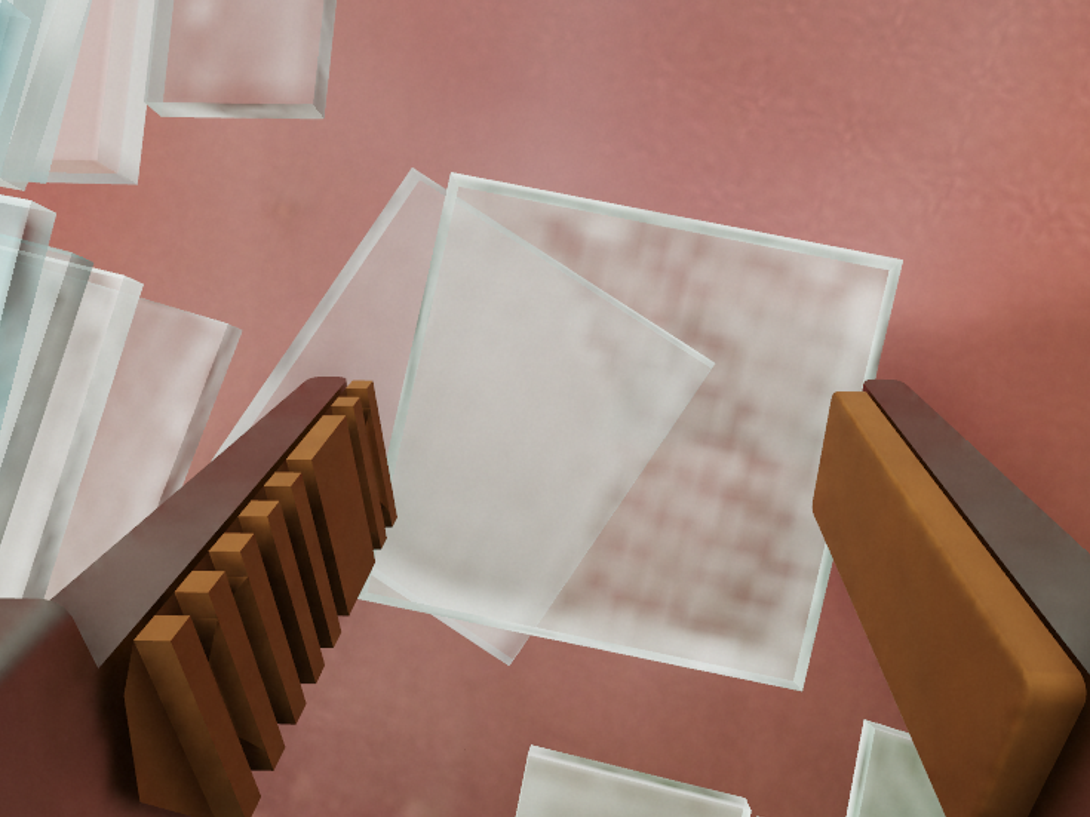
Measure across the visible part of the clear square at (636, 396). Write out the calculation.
Physical span ≈ 4.8 cm
Endpoints: (585, 646), (674, 215)
Apparent span = √((674 - 585)² + (646 - 215)²) = 440 px
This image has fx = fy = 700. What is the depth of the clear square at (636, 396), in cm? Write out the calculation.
Distance = focal length · physical span / apparent span = 700 · 4.8 / 440 = 7.6 cm
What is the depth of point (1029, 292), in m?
0.098
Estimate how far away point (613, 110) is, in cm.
9.9
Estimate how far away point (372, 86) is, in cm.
10.0
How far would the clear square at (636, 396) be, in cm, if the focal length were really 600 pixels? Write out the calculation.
Distance = focal length · physical span / apparent span = 600 · 4.8 / 440 = 6.5 cm
